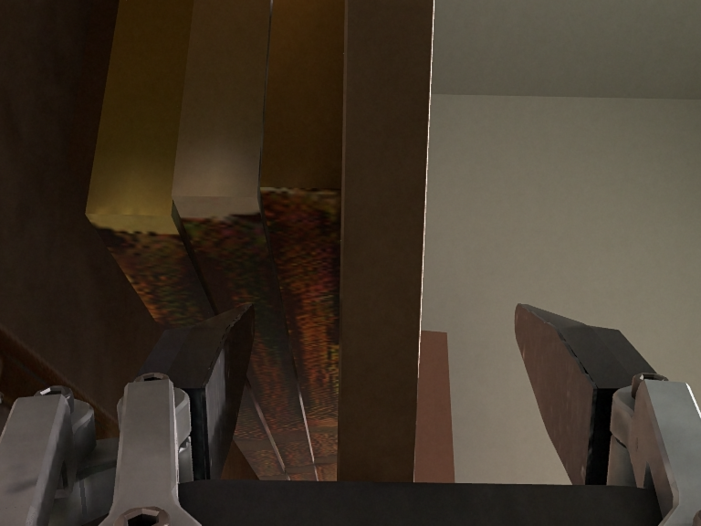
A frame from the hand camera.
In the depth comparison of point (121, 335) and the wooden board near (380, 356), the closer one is the wooden board near (380, 356).
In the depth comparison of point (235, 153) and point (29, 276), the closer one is point (235, 153).
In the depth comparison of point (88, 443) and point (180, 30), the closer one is point (88, 443).
